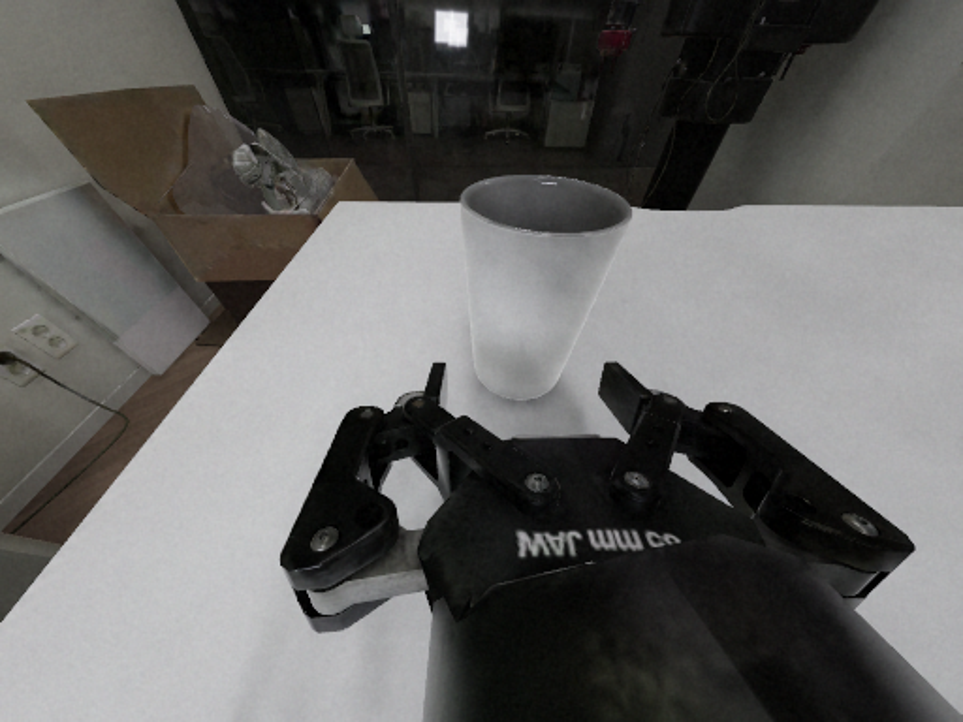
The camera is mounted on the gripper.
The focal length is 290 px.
remaining TCP advance to pixel 555,361:
11 mm.
pixel 555,361 left/right of gripper:
Right.
pixel 439,316 left or right of hand:
Left.
Own-frame vertical end effector shift toward pixel 828,390:
Down.
pixel 828,390 lateral displacement from the jaws:
Right: 255 mm.
depth of pixel 439,316:
282 mm.
